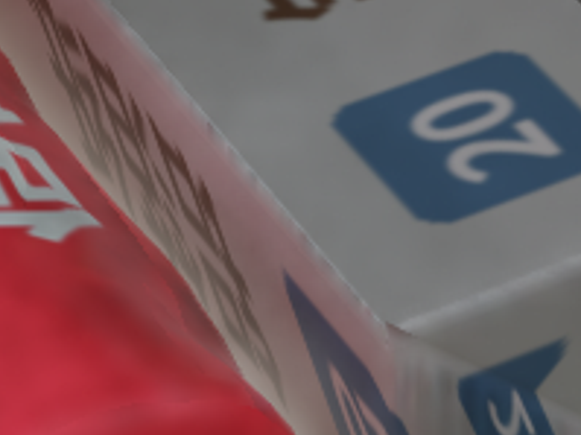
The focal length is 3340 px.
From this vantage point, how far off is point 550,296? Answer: Relative to the camera, point 550,296 sits at a depth of 13.3 inches.
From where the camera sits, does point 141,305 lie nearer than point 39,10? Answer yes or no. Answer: Yes.
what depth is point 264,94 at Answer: Point 264,94 appears at a camera distance of 14.1 inches.
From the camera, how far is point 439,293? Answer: Point 439,293 has a depth from the camera of 13.0 inches.
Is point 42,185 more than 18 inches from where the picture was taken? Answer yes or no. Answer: No.
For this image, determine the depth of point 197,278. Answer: Point 197,278 lies at roughly 14.8 inches from the camera.
